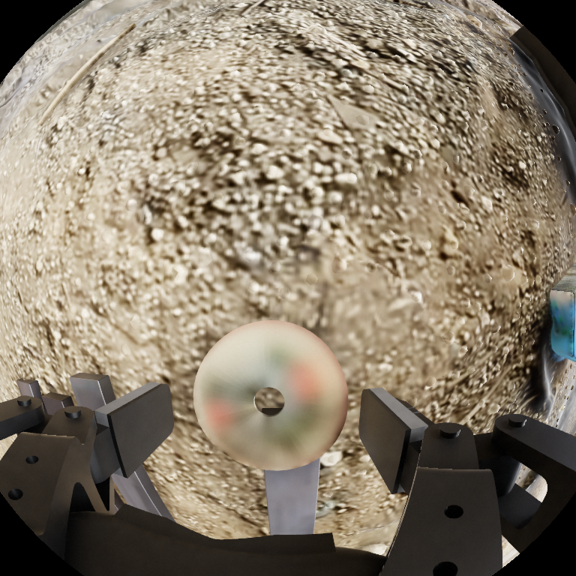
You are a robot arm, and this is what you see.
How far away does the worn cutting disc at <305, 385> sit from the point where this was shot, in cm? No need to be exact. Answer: 8 centimetres
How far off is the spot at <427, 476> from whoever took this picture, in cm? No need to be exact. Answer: 2 centimetres
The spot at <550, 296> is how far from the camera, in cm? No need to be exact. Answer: 9 centimetres
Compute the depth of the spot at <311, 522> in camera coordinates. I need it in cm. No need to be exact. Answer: 9 centimetres
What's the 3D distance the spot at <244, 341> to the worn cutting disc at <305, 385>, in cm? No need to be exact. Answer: 3 centimetres
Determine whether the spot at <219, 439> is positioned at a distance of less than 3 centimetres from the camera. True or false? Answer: False
